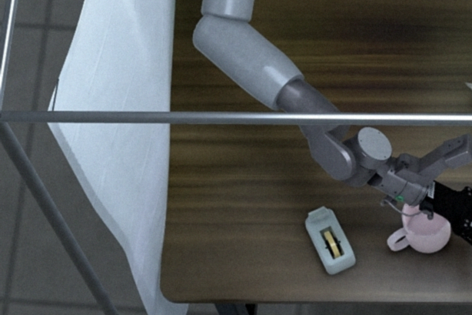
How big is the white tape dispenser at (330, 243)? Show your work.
Actual span ≈ 11.3 cm
Endpoints: (315, 210), (343, 269)
Span in pixels = sqrt((343 - 315)^2 + (269 - 210)^2) = 65 px
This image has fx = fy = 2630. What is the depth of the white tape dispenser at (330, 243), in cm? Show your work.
Distance from the camera = focal length * actual span / span in pixels = 2630 * 11.3 / 65 = 457.2 cm
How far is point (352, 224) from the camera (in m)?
4.594
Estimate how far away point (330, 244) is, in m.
4.519
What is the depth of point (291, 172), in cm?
463.4
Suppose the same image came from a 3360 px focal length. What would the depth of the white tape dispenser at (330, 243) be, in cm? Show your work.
Distance from the camera = focal length * actual span / span in pixels = 3360 * 11.3 / 65 = 584.1 cm
